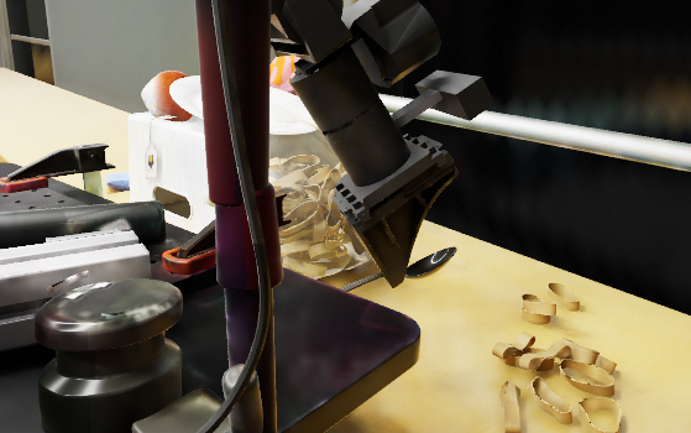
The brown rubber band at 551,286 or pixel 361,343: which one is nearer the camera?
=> Should be pixel 361,343.
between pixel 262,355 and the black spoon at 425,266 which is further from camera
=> I think the black spoon at 425,266.
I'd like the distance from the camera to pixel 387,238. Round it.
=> Close to 51 cm.
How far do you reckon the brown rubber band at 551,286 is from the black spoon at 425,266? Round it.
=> Straight line: 24 cm.
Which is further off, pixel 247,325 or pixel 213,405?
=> Pixel 213,405, I'd say.
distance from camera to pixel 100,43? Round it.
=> I'd say 212 cm.
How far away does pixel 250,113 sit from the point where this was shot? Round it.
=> Roughly 18 cm from the viewpoint.
